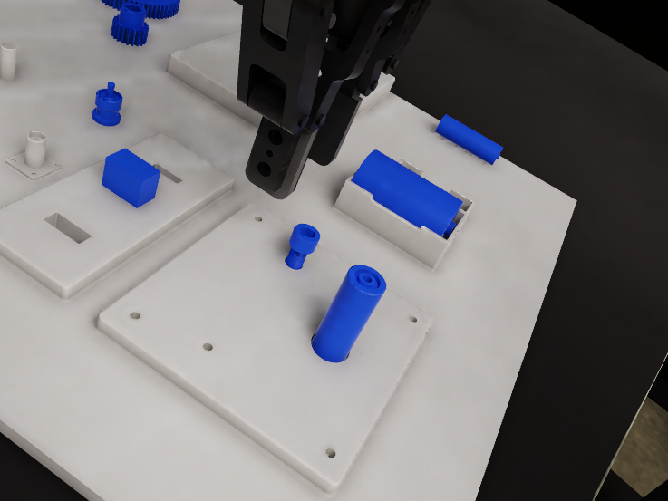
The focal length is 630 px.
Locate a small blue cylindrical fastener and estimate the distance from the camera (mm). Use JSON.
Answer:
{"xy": [304, 234], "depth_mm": 294}

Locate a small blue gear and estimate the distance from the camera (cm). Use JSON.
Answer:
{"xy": [134, 17], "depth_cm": 40.3}

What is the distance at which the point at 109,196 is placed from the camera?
28.8cm

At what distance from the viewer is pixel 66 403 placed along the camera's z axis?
0.709 feet

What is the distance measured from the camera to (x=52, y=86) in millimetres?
348

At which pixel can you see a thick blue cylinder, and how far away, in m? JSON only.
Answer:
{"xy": [403, 187], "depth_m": 0.343}

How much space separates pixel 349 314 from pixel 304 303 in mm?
41

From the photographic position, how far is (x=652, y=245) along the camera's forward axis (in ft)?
1.60

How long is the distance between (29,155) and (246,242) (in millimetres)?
106

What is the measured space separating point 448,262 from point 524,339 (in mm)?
59

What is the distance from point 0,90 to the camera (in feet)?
1.08

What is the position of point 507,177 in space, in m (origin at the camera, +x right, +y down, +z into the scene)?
(0.127, -0.054, 0.468)

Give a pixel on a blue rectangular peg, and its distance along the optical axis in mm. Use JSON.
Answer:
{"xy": [139, 187], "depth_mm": 280}

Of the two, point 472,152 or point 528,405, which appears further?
point 472,152

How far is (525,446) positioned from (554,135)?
37.3 centimetres

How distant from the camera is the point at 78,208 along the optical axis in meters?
0.28

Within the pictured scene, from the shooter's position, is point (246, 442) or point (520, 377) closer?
point (246, 442)

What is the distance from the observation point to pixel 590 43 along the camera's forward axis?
0.90 m

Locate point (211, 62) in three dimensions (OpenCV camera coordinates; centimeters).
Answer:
(-7.9, -12.1, 40.6)

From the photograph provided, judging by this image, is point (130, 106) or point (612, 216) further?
point (612, 216)

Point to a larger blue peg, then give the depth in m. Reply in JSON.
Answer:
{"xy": [369, 289], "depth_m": 0.240}

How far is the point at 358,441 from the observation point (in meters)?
0.24
